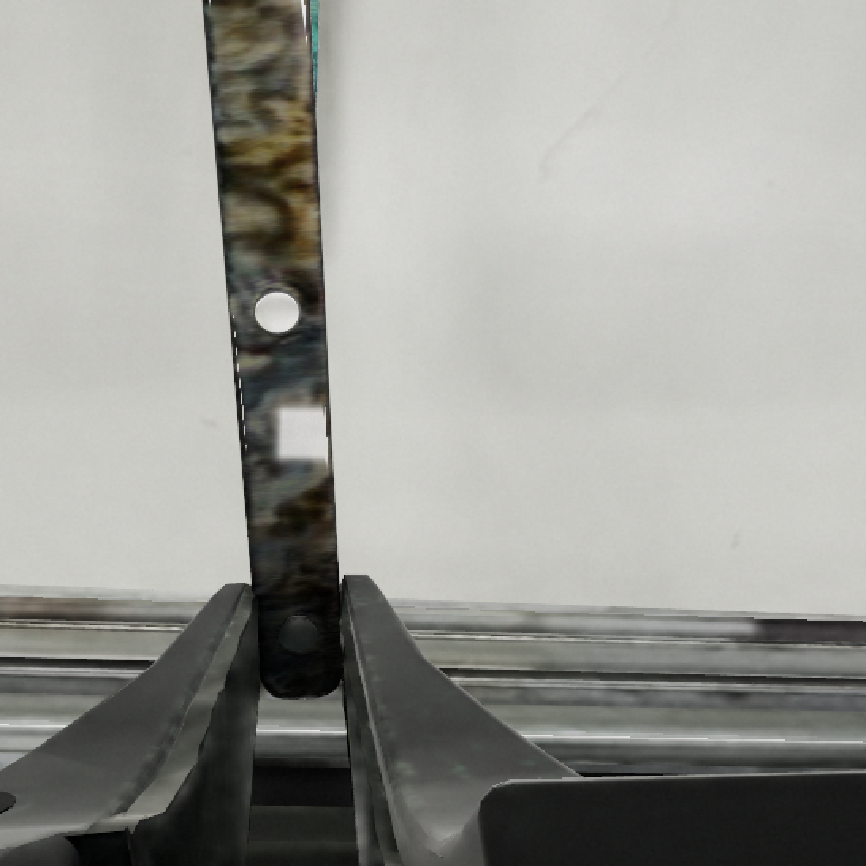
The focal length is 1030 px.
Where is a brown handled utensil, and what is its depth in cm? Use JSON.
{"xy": [265, 19], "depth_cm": 11.2}
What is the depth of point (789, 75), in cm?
17.9
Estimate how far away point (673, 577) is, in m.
0.233
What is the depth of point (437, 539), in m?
0.226
